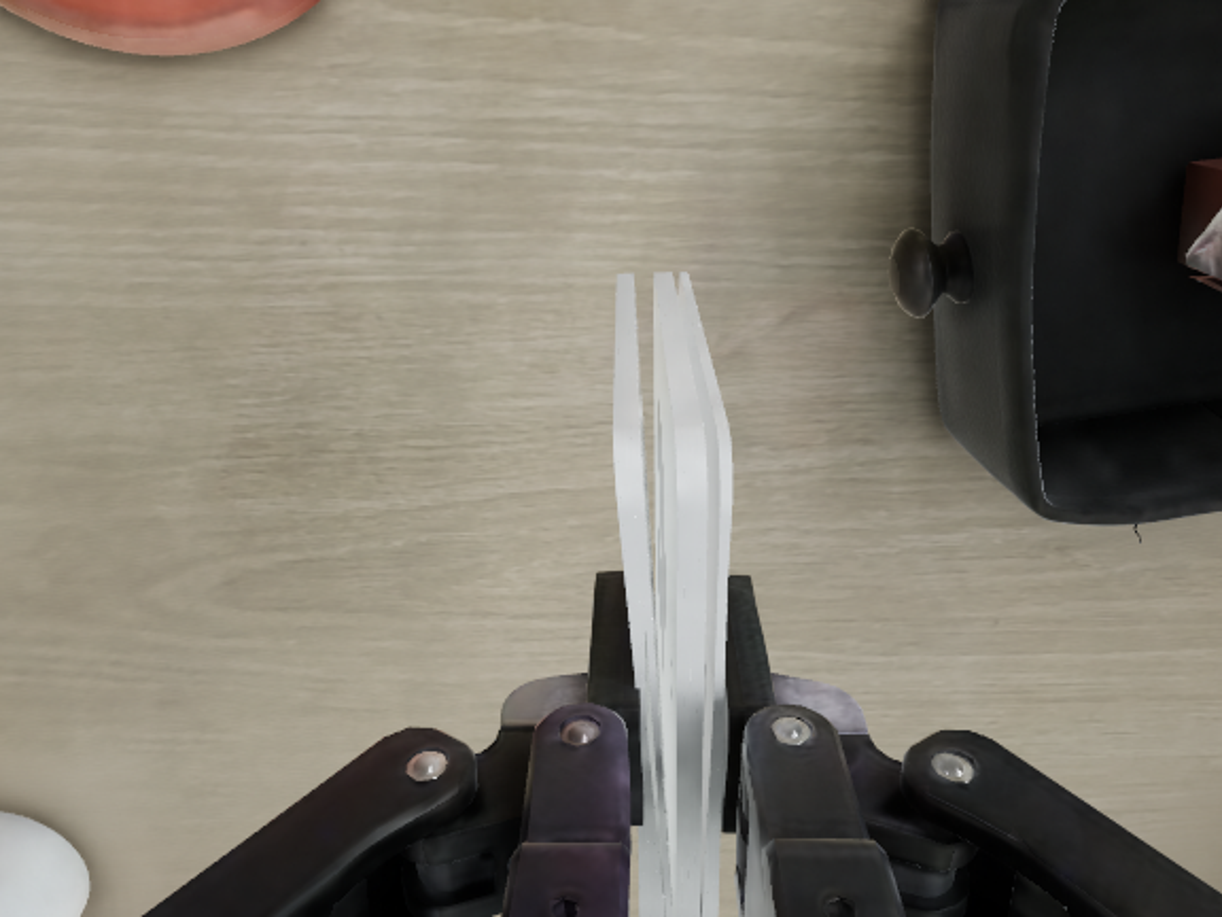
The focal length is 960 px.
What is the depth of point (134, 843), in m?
0.379
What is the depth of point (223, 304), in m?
0.292
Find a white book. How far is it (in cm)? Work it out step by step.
Location: (701, 476)
Opposite edges: (626, 594), (727, 594)
Span in the image = 727 - 626 = 101 px
True span ≈ 1.3 cm
Distance = focal length × true span / span in the image = 960 × 1.3 / 101 = 12.4 cm
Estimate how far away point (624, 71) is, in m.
0.268
